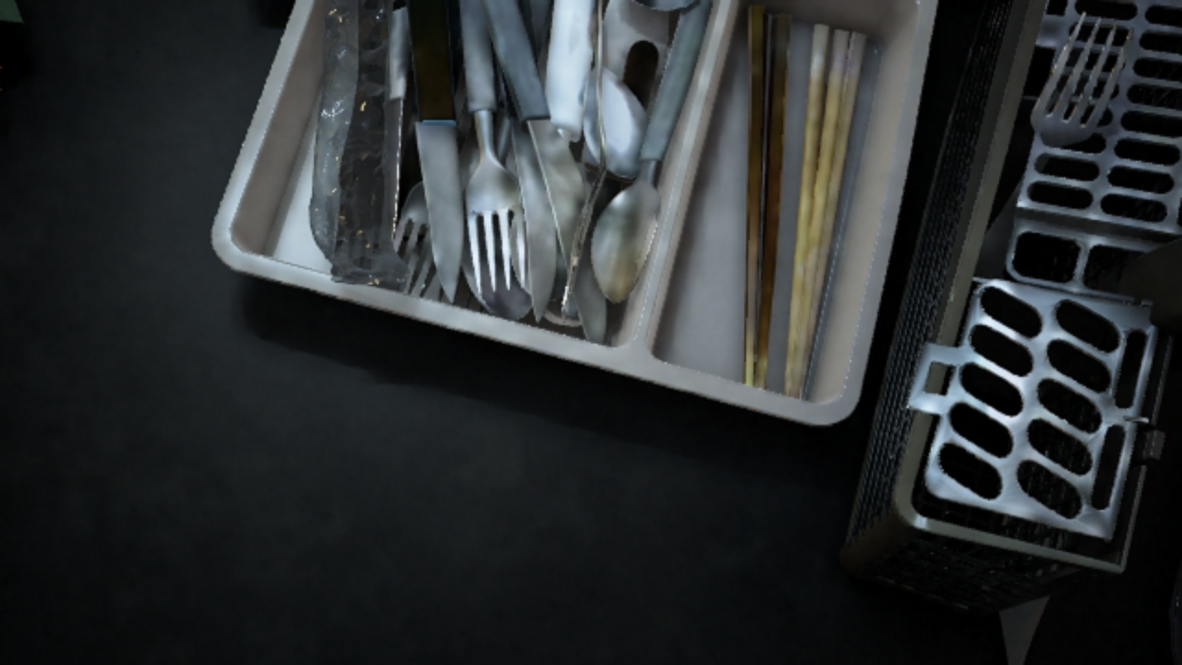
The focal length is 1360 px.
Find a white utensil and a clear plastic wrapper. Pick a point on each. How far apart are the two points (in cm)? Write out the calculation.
White utensil: at (575, 34), depth ≈ 65.0 cm
Clear plastic wrapper: at (338, 226), depth ≈ 59.4 cm
Difference in the image plane ≈ 14.0 cm
Depth difference = 65.0 − 59.4 = 5.6 cm
Total distance = √(difference in the image plane² + depth difference²) = √(14.0² + 5.6²) = 15.1 cm
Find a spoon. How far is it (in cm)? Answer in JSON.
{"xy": [614, 266], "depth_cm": 61.5}
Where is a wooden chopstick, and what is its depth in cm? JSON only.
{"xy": [752, 313], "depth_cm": 63.4}
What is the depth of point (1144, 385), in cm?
48.3
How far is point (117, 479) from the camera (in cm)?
60.0
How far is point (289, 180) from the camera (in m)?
0.64
